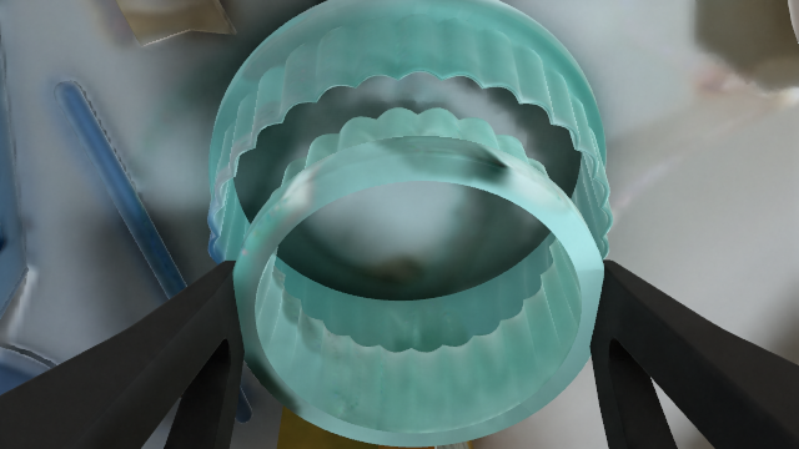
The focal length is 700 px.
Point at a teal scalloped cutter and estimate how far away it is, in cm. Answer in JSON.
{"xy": [328, 393], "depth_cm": 14.4}
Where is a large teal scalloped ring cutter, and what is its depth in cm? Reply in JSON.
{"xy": [332, 59], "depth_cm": 12.8}
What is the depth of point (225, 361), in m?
0.12
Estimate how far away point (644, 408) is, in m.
0.11
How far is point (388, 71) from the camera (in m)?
0.12
